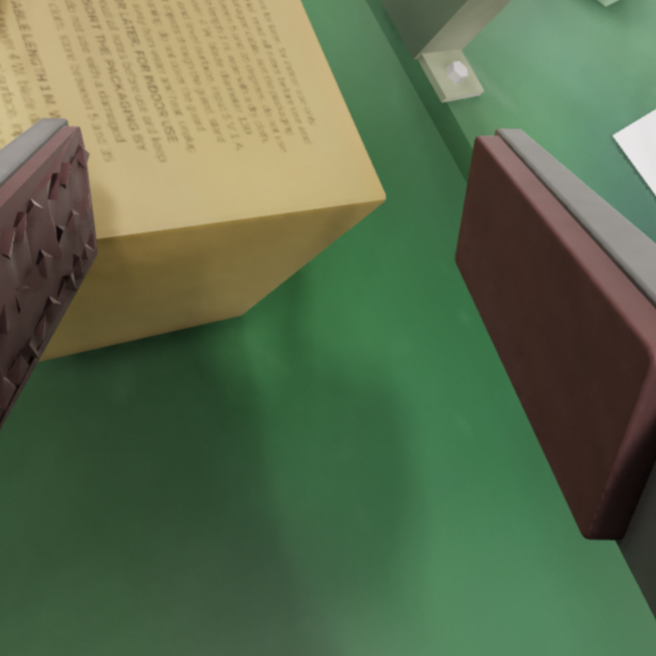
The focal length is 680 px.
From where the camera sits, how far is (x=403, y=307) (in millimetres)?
298

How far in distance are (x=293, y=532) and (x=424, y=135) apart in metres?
0.212

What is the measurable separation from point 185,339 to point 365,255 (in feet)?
0.315

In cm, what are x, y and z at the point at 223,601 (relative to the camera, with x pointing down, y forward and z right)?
(8.7, 21.4, -3.4)

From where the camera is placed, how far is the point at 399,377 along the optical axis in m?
0.283

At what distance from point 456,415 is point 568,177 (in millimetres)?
223

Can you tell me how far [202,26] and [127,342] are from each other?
0.105 metres

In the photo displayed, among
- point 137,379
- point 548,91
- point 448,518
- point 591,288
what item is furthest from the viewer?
point 548,91

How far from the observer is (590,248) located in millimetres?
63

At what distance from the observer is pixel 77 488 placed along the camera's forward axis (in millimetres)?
203

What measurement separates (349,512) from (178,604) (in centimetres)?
7.1

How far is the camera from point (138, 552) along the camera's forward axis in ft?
0.675

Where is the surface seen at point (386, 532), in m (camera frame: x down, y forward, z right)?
(0.076, 0.254, 0.021)

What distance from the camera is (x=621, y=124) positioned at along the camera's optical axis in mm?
455

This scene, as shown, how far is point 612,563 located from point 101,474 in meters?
0.229

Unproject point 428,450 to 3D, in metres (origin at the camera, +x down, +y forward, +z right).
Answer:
(0.050, 0.278, 0.040)

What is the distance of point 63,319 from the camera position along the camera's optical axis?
17.8cm

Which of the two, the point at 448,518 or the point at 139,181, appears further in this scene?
the point at 448,518

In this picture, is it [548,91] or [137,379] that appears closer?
[137,379]

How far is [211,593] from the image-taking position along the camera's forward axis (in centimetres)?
21.3

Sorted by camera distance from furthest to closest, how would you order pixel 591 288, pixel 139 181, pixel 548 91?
1. pixel 548 91
2. pixel 139 181
3. pixel 591 288

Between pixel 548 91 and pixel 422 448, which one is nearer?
pixel 422 448

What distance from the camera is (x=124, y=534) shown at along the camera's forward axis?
8.08 inches
